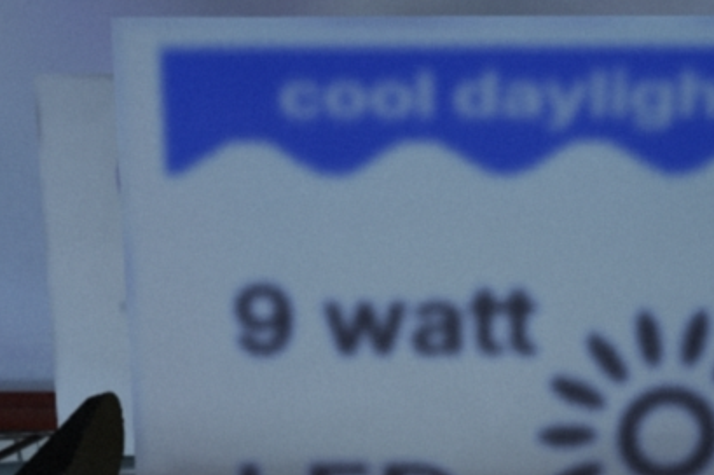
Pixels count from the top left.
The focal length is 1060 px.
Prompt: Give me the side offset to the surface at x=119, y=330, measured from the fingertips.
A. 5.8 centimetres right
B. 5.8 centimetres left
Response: B. 5.8 centimetres left

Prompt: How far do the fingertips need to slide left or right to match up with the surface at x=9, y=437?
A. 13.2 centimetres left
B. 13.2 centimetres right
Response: A. 13.2 centimetres left

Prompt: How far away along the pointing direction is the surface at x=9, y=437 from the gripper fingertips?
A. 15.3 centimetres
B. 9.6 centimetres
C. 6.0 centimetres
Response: A. 15.3 centimetres

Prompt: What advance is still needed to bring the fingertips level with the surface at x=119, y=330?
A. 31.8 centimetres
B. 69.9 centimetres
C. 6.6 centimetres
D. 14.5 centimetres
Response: C. 6.6 centimetres

